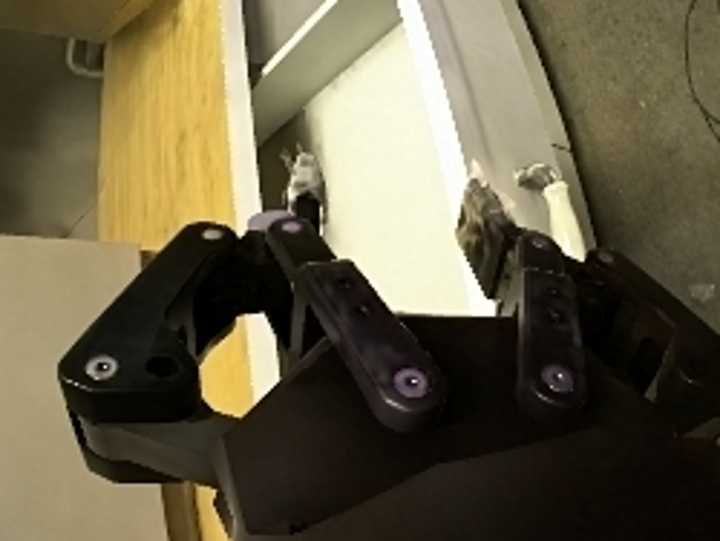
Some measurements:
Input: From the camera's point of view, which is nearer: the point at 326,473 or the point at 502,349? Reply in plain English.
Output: The point at 326,473 is nearer.
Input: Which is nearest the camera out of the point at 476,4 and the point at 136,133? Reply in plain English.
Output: The point at 476,4 is closer to the camera.
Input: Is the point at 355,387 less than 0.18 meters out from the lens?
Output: Yes.
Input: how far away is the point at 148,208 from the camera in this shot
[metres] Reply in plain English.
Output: I'd estimate 0.689 meters.
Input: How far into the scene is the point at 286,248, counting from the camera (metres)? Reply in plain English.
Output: That's 0.114 meters.
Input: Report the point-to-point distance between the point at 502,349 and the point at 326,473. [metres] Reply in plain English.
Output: About 0.044 meters.
